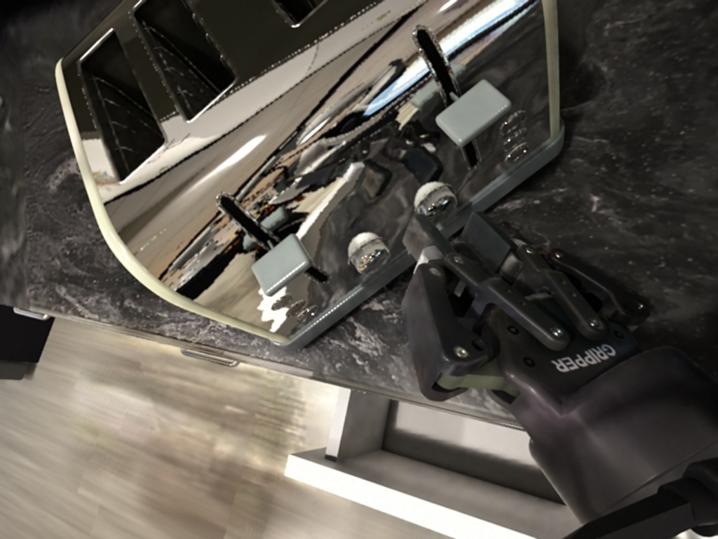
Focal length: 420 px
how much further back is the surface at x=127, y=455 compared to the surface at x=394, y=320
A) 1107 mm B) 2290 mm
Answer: A)
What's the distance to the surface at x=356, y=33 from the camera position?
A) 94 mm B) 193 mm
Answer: B)
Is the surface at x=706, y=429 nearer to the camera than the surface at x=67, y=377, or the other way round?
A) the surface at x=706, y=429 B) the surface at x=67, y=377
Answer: A)
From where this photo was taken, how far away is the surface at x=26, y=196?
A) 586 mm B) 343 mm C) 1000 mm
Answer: A)
